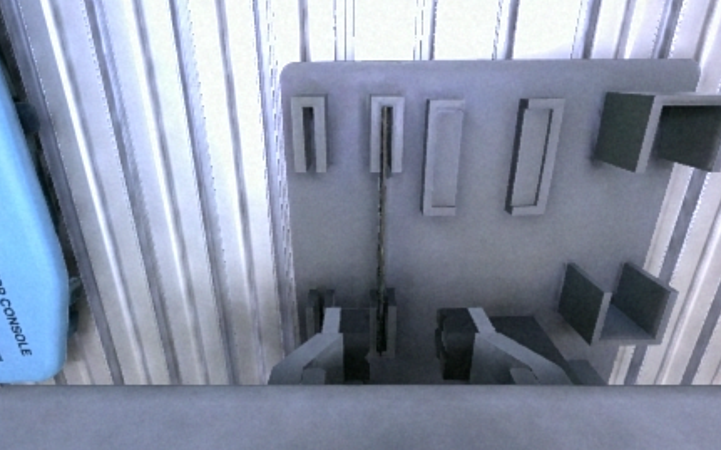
Tell me the distance from the camera to the point at (20, 96).
1. 0.067 meters
2. 0.209 meters
3. 0.118 meters
4. 0.370 meters
Answer: 2. 0.209 meters
In three-dimensional space, how far apart are the point at (174, 310) and the point at (683, 322)?
1. 0.504 meters
2. 0.333 meters
Answer: 2. 0.333 meters
Which is nearer in depth, the point at (643, 342) or the point at (683, 322)?
1. the point at (683, 322)
2. the point at (643, 342)
Answer: 2. the point at (643, 342)
Give me the range from the camera to the point at (671, 405).
1. 0.076 meters
2. 0.050 meters
Answer: 1. 0.076 meters
Need to know the nearer one: the point at (174, 310) or the point at (89, 104).
1. the point at (174, 310)
2. the point at (89, 104)
Answer: 2. the point at (89, 104)
Estimate depth: the point at (191, 286).
1. 0.375 meters
2. 0.246 meters
3. 0.572 meters
4. 0.162 meters
Answer: 2. 0.246 meters
Please give distance of the point at (89, 104) from the point at (671, 405).
1. 0.561 meters
2. 0.263 meters
3. 1.198 meters
4. 2.559 meters
Answer: 2. 0.263 meters
